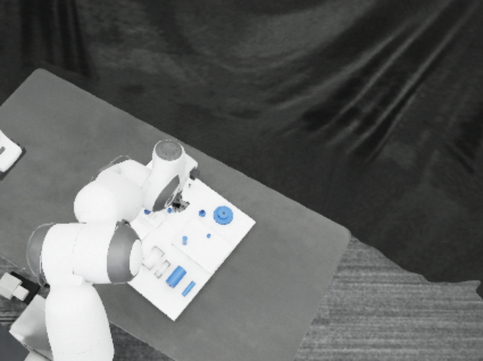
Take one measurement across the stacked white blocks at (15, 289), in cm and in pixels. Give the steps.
True span ~ 8.7 cm
Opposite edges: (12, 297), (22, 277)
Span in the image = sqrt((22 - 12)**2 + (297 - 277)**2) = 22 px
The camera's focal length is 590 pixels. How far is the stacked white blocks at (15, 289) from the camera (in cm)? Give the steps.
Depth = focal length * true span / span in the image = 590 * 8.7 / 22 = 233.3 cm
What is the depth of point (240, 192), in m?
1.870
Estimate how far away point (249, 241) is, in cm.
179.2
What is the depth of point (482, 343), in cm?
246.0
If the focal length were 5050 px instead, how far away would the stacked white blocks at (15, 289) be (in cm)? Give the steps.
Depth = focal length * true span / span in the image = 5050 * 8.7 / 22 = 1997.0 cm
